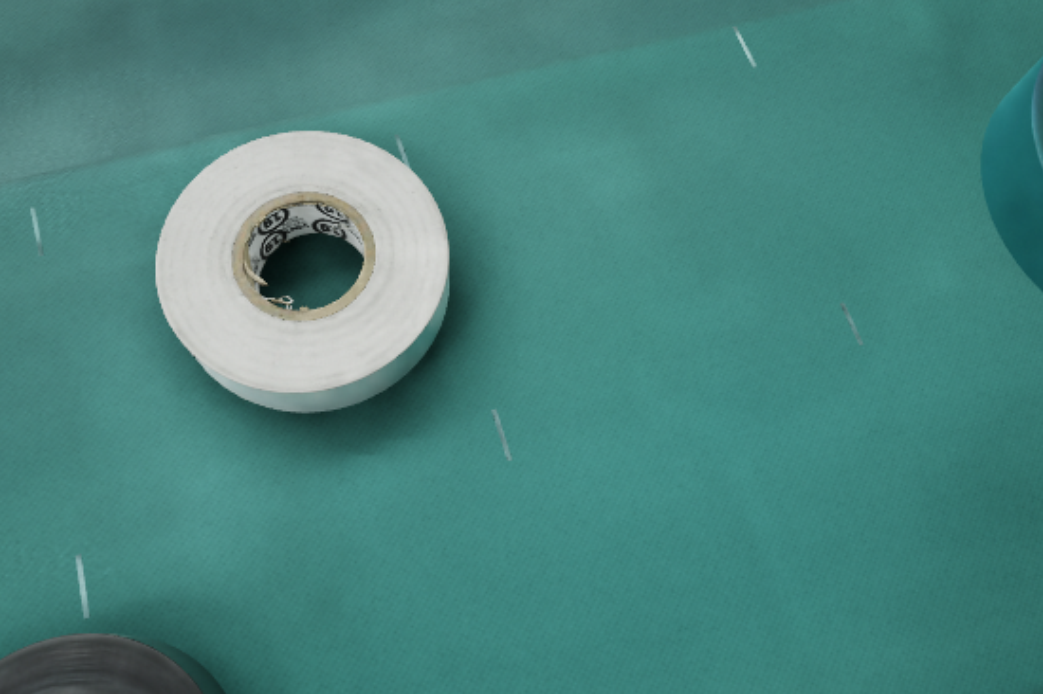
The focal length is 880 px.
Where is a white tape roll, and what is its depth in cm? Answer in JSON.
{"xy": [346, 175], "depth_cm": 24.3}
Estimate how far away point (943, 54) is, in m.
0.298
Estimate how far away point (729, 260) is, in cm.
26.5
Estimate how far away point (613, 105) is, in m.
0.281
